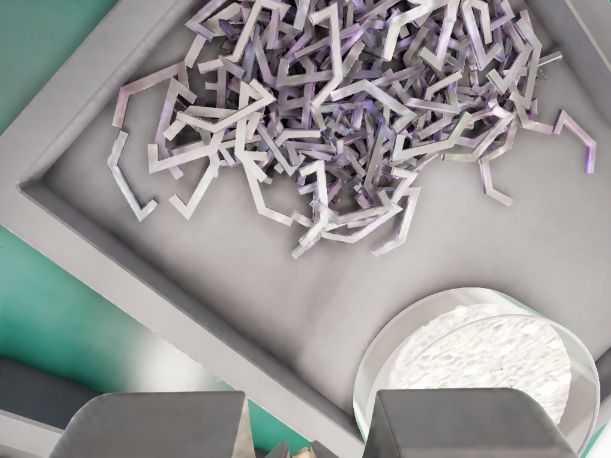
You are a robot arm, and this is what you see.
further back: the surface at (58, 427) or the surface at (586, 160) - the surface at (586, 160)
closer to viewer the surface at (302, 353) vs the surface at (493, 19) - the surface at (493, 19)
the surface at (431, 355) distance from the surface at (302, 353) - 6 cm
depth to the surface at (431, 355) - 19 cm
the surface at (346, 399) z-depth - 21 cm
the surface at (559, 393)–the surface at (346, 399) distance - 11 cm
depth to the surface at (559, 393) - 21 cm
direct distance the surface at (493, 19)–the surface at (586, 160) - 8 cm
